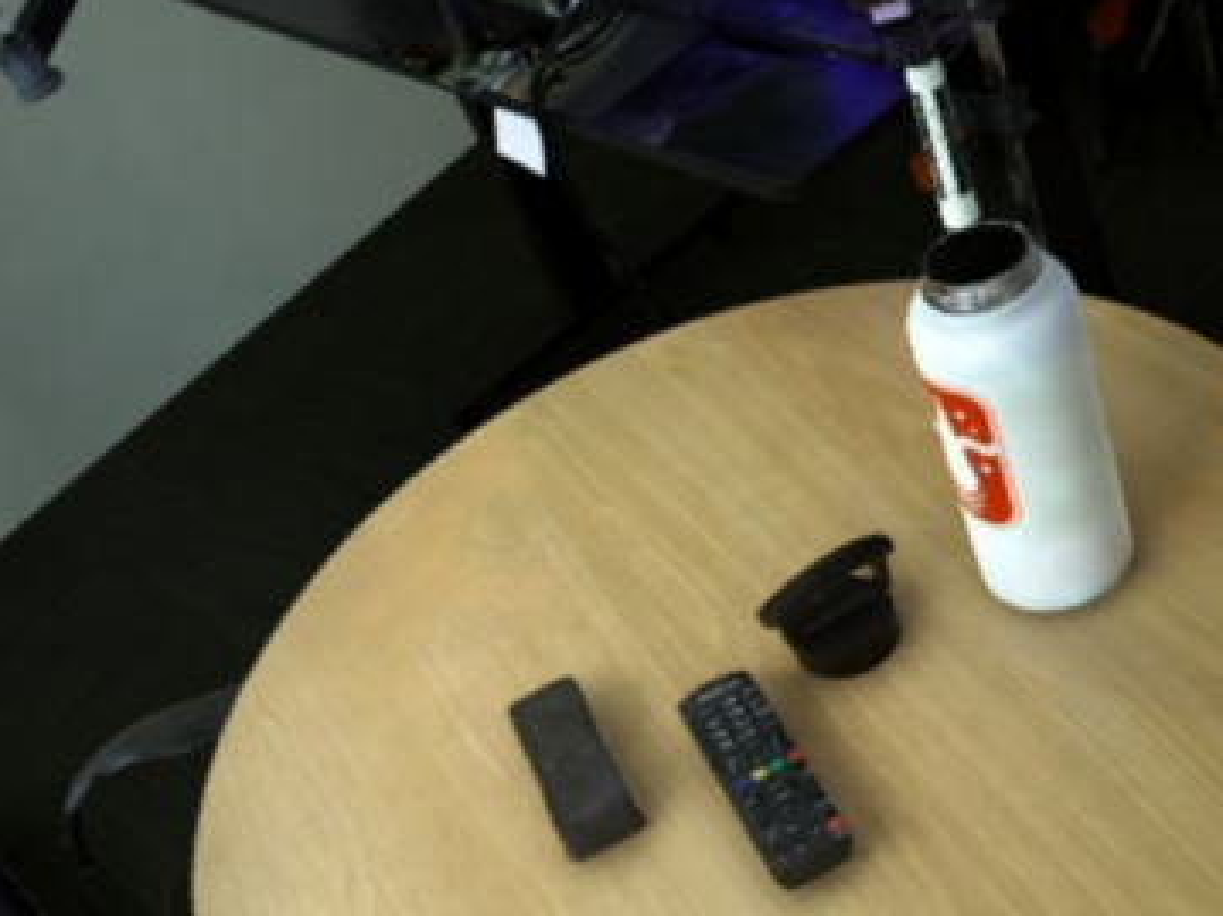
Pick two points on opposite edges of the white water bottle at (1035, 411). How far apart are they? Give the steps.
Real span: about 8.8 cm
Endpoints: (940, 435), (1100, 395)
Span in the image = sqrt((1100 - 940)^2 + (435 - 395)^2) = 165 px
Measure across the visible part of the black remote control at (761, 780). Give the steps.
Real span: about 4.9 cm
Endpoints: (728, 800), (803, 757)
Span in the image = sqrt((803 - 728)^2 + (800 - 757)^2) = 86 px
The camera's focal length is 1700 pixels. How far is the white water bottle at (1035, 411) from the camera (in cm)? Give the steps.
Distance = focal length * real span / span in the image = 1700 * 8.8 / 165 = 90.7 cm
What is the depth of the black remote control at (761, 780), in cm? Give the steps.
Distance = focal length * real span / span in the image = 1700 * 4.9 / 86 = 96.9 cm
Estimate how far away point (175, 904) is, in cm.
146.8
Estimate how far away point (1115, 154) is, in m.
2.408
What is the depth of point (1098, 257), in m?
1.573
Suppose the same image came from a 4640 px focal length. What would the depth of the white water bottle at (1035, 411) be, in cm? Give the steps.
Distance = focal length * real span / span in the image = 4640 * 8.8 / 165 = 247.5 cm
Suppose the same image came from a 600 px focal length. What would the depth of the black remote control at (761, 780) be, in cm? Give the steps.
Distance = focal length * real span / span in the image = 600 * 4.9 / 86 = 34.2 cm
